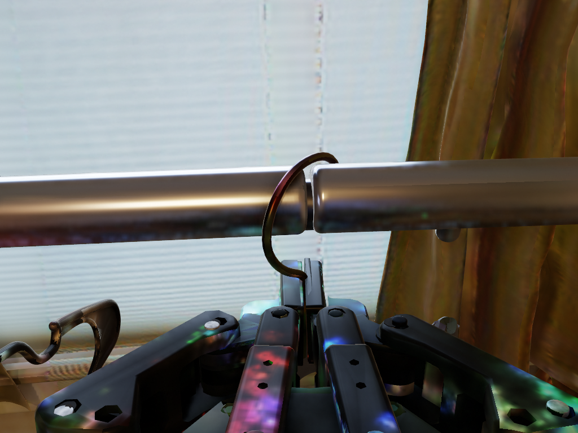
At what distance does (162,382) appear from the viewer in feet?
0.483

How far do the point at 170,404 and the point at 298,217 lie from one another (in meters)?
0.064

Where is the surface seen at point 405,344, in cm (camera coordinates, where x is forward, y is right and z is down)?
(15.7, 3.2, 3.5)

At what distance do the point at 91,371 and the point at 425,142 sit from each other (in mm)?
791

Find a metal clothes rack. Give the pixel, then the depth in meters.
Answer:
(504,197), 0.177 meters

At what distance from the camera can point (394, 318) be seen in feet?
0.539

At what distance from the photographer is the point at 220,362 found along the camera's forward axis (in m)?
0.163

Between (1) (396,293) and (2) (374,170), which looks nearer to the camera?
(2) (374,170)

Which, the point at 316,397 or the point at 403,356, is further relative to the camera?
the point at 403,356

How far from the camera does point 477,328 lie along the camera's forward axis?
1270 millimetres

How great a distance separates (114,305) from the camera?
1.416 feet

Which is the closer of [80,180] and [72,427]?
[72,427]

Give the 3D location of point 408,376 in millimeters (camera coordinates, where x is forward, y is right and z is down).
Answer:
(164, 34, 46)

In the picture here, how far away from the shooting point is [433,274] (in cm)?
110.2

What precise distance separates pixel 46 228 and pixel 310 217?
7.9cm

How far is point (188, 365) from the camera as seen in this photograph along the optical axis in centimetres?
16.5

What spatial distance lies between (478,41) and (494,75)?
61mm

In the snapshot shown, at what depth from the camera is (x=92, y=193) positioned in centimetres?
17.0
